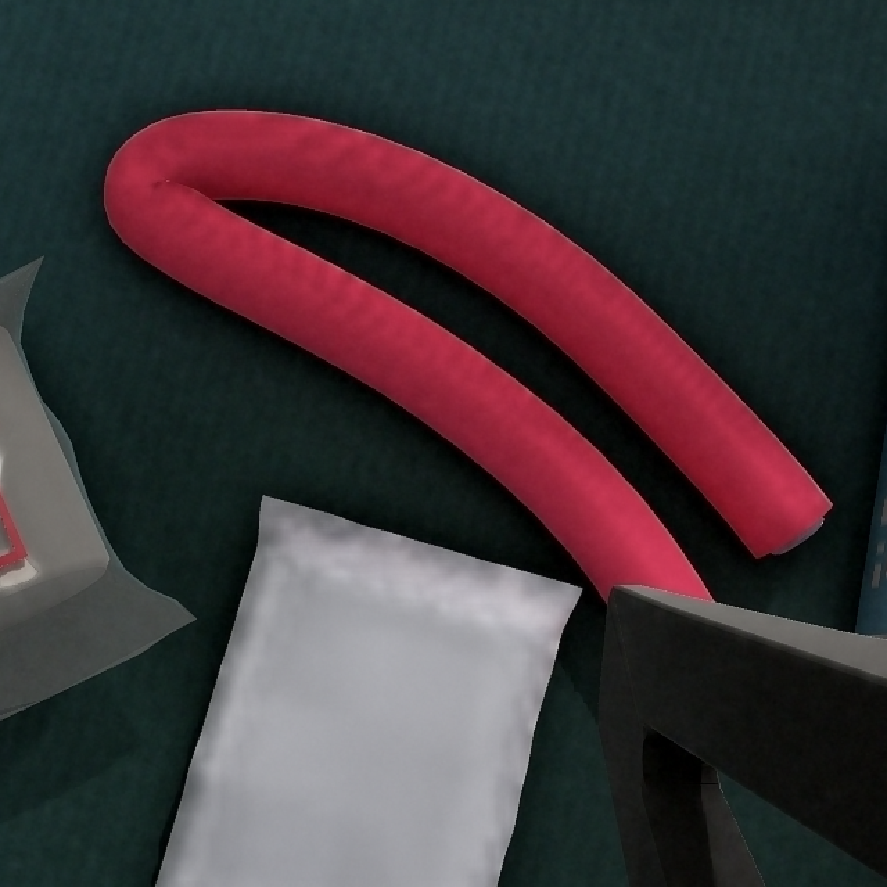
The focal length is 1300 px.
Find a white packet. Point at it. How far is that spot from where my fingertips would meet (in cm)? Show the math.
Where the fingertips would meet: at (203, 654), depth ≈ 11.5 cm
White packet: at (394, 729), depth ≈ 19.8 cm
Ahead = object depth - fingertip depth = 19.8 - 11.5 = 8.3 cm
Right of the fingertips ≈ 2.2 cm
Down from the fingertips ≈ 2.5 cm
Straight-line distance = √(ahead² + right² + down²) = √(8.3² + 2.2² + 2.5²) = 8.9 cm
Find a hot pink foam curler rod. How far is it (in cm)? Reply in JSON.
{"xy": [593, 306], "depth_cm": 21.0}
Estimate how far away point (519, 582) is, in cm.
20.8
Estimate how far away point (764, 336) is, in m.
0.225
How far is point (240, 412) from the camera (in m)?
0.223
